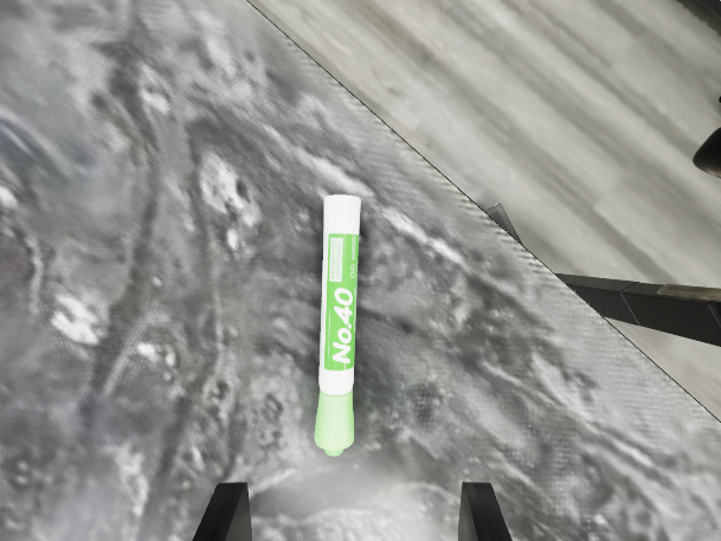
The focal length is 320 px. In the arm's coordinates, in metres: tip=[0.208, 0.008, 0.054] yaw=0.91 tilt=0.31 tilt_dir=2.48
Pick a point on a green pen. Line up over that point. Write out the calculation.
Green pen: pixel (345, 311)
Where the gripper would land: (356, 384)
Gap right in the picture ≈ -0.005 m
Gap up in the picture ≈ 0.041 m
Picture right, in the arm's axes = (cos(yaw), sin(yaw)) = (cos(0.91), sin(0.91)) = (0.614, 0.790)
Picture up, in the arm's axes = (-sin(yaw), cos(yaw)) = (-0.790, 0.614)
Move = gap right × picture right + gap up × picture up = -0.005 × (0.614, 0.790) + 0.041 × (-0.790, 0.614) = (-0.035, 0.021) m
New position = tip + move = (0.208, 0.008) + (-0.035, 0.021) = (0.173, 0.029) m
Length of the move = √((-0.035)² + 0.021²) = 0.041 m
Already lined up (within 0.02 m)? 0.041 ≥ 0.02, so no
